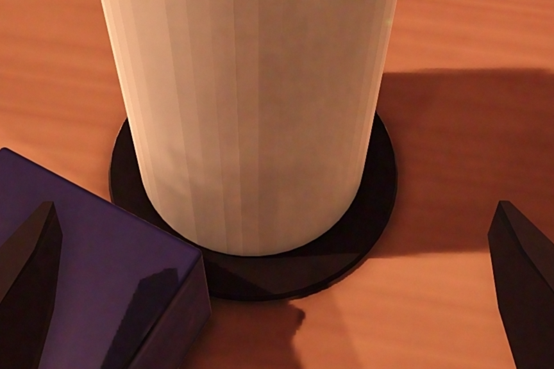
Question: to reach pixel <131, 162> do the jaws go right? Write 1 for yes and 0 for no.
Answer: 0

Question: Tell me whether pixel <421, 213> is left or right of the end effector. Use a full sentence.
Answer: For alignment with pixel <421, 213>, the direction of travel is right.

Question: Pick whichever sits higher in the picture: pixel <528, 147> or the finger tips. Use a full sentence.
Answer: Pixel <528, 147> is higher in the picture.

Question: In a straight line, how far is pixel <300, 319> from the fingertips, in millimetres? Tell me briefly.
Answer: Measured from the fingertips, pixel <300, 319> is 72 mm away.

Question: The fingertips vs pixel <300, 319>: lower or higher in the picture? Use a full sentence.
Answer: The fingertips are higher in the picture.

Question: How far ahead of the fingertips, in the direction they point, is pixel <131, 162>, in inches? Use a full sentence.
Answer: Moving straight along its axis, the tool tip reaches the level of pixel <131, 162> after 2.8 in.

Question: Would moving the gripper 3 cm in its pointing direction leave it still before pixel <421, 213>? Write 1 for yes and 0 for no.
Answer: 1

